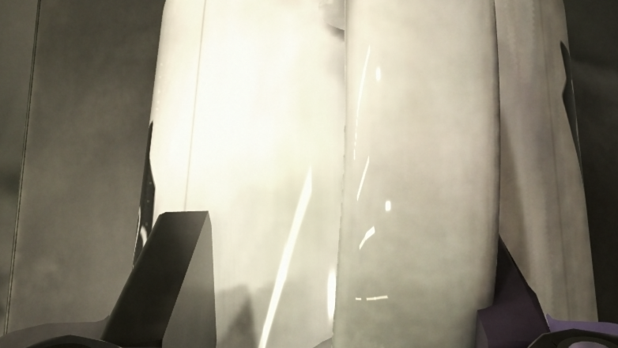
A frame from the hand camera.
**Question:** Give the range difference of the surface at 511,139 relative to the surface at 617,336. A rough figure will do.
**Answer:** 6 cm

**Question:** What's the length of the vector from the surface at 467,275 to the surface at 431,19? A rough figure will do.
**Answer:** 3 cm

**Question:** Is the surface at 378,38 less than 17 cm away from where the picture was taken? Yes or no?
**Answer:** Yes

**Question:** What is the depth value of the surface at 431,19? A rough figure will do.
**Answer:** 9 cm

